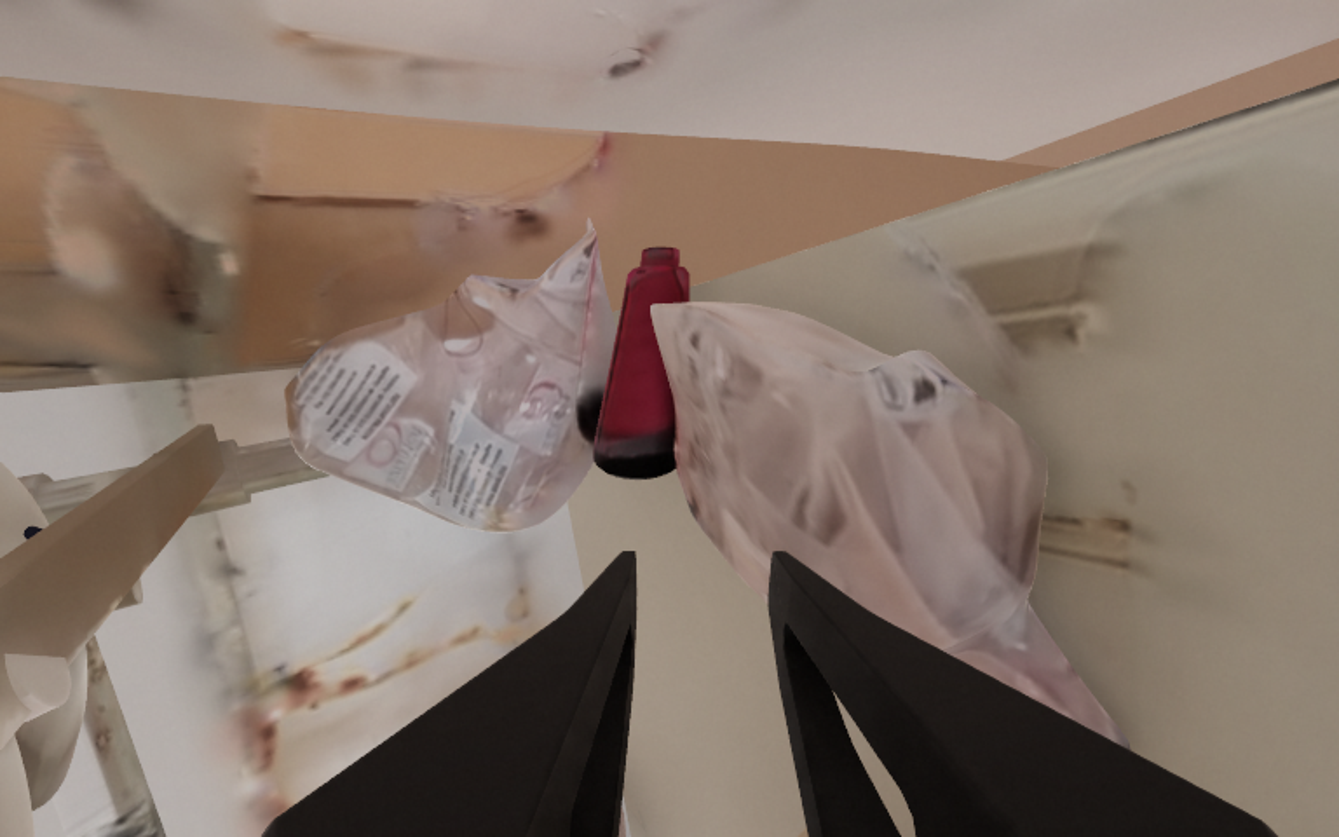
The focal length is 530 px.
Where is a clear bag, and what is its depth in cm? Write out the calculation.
Pixel: (436, 438)
Edges: (430, 308), (531, 526)
Span in pixels = √((531 − 430)² + (526 − 308)²) = 240 px
Physical span ≈ 11.9 cm
Depth = focal length × physical span / span in pixels = 530 × 11.9 / 240 = 26.3 cm
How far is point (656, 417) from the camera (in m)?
0.232
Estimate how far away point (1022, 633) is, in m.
0.141
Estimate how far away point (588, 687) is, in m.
0.058
